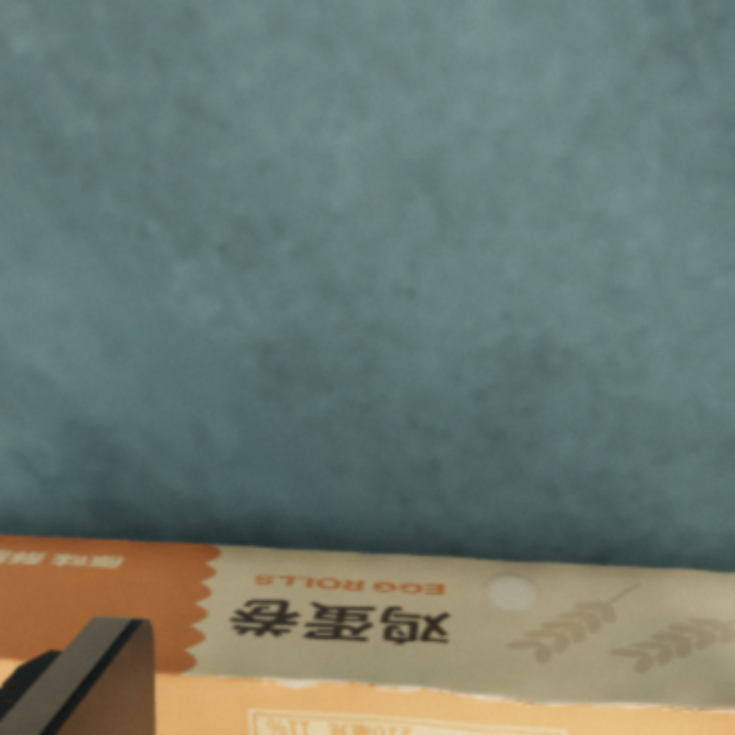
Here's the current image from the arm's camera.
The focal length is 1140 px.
From the camera, how far is the surface at (41, 644) in cm?
Approx. 21.3 centimeters.
Is the surface at (603, 615) more distant from the camera than 30 centimeters? Yes or no?
No.
Where along the depth axis is the surface at (265, 729), counting from the camera in cm?
Approx. 20.6 centimeters.
Between the surface at (265, 729) and the surface at (603, 615), what's the distance in cm?
Approx. 7.1 centimeters.
What is the distance between the surface at (410, 591) and the surface at (218, 711), measured point to point in cm?
Approx. 4.9 centimeters.
Kindly provide the distance between the surface at (186, 650) and the surface at (512, 605). In cm, please.
Approx. 6.6 centimeters.
